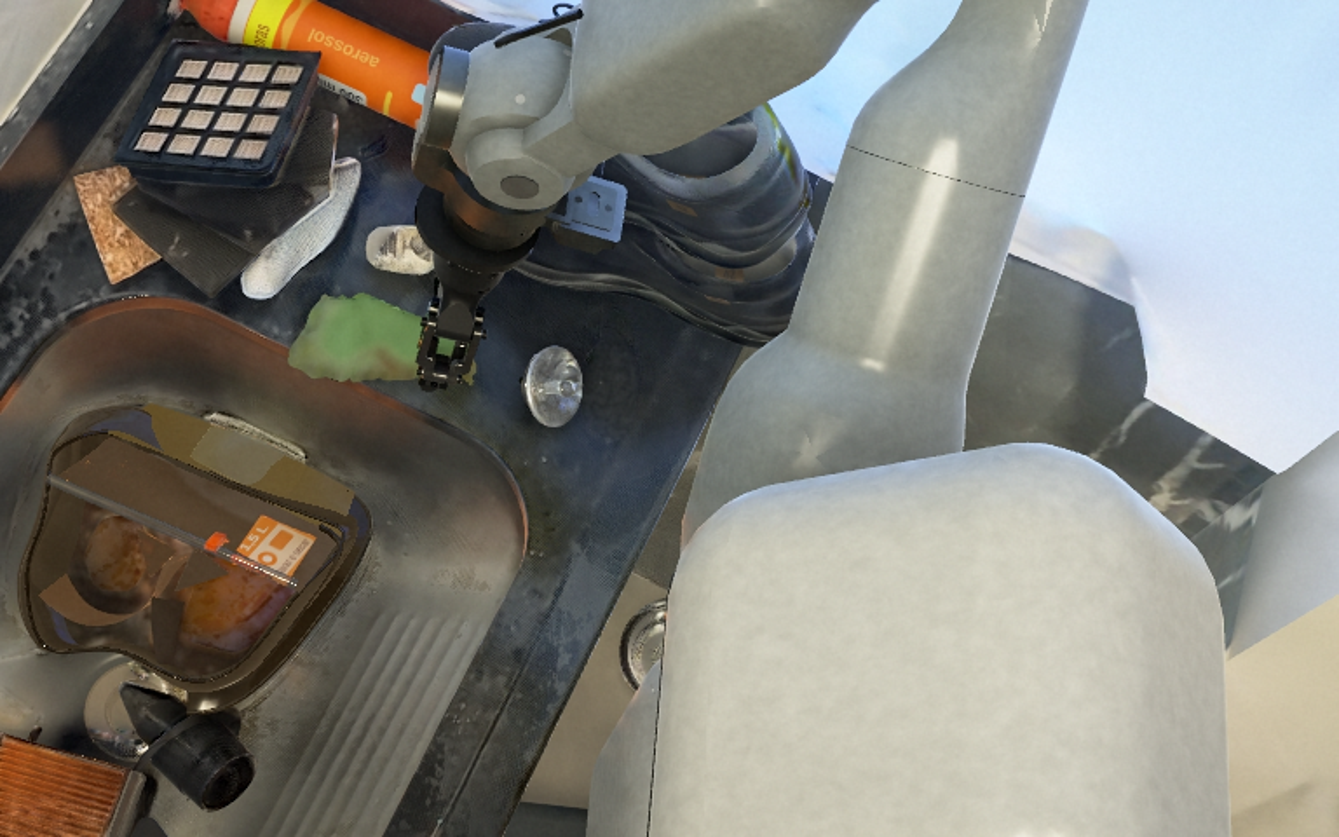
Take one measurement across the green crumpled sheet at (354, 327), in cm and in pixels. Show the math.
Actual size ~ 6.4 cm
Opposite edges: (354, 296), (354, 381)
Apparent size = 381 - 296 = 85 px
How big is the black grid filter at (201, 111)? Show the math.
Actual size ~ 11.8 cm
Opposite edges: (139, 106), (301, 121)
Apparent size = sqrt((301 - 139)**2 + (121 - 106)**2) = 163 px
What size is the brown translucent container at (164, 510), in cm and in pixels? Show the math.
Actual size ~ 24.2 cm
Opposite edges: (42, 489), (322, 615)
Apparent size = sqrt((322 - 42)**2 + (615 - 489)**2) = 307 px
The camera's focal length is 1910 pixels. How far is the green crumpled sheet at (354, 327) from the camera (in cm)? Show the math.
Distance = focal length * actual size / apparent size = 1910 * 6.4 / 85 = 143.8 cm
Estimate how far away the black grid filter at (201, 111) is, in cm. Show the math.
Distance = focal length * actual size / apparent size = 1910 * 11.8 / 163 = 138.3 cm
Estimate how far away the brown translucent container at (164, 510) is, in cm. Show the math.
Distance = focal length * actual size / apparent size = 1910 * 24.2 / 307 = 150.6 cm
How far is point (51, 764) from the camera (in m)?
1.415
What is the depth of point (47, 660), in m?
1.499
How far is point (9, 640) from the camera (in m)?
1.495
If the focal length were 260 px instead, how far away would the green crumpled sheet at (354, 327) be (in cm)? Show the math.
Distance = focal length * actual size / apparent size = 260 * 6.4 / 85 = 19.6 cm
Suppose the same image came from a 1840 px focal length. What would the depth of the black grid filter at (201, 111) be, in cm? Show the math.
Distance = focal length * actual size / apparent size = 1840 * 11.8 / 163 = 133.2 cm
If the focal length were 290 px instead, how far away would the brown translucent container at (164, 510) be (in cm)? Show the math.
Distance = focal length * actual size / apparent size = 290 * 24.2 / 307 = 22.9 cm
